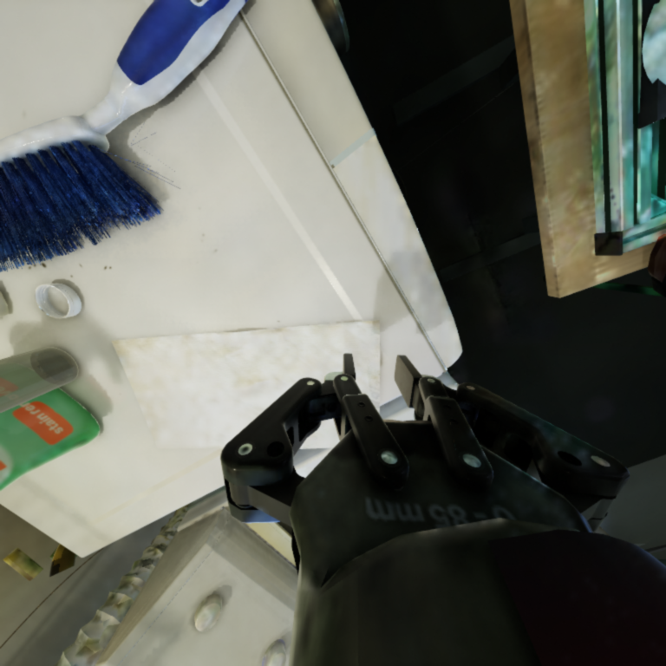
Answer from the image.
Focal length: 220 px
The small bottle near (x=61, y=370) and the white bottle cap near (x=48, y=302) sit about 0.071 metres from each other.
Looking at the white bottle cap near (x=48, y=302) and the dryer knob near (x=273, y=656), the one further back is the dryer knob.
As far as I can tell, the small bottle near (x=61, y=370) is 0.224 metres from the camera.
Relative to the camera, the point at (x=395, y=0) sits at a depth of 0.848 metres.
The point at (x=94, y=288) is at a depth of 0.212 metres.
